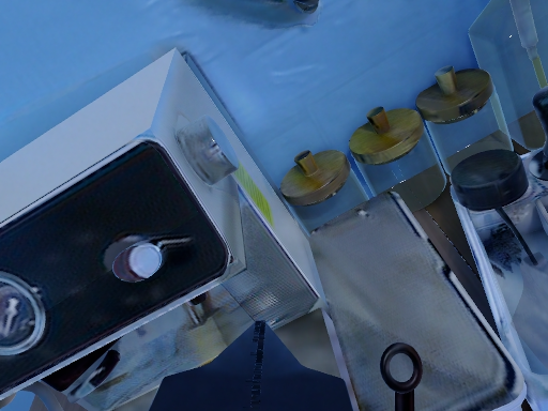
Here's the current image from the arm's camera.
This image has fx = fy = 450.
The off-center distance of the dark utensil from the gripper centerline is 6 cm right.
The lateral shift required before the jaws line up with the spot at <470, 275> is 20 cm right.
To center on the black coffee leveller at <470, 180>, the arm must translate right.
In the end effector frame, the vertical misalignment between the approach axis and the dark utensil is 8 cm down.
For the spot at <107, 309> versus the spot at <259, 309>, the item nearer the tool tip is the spot at <107, 309>.
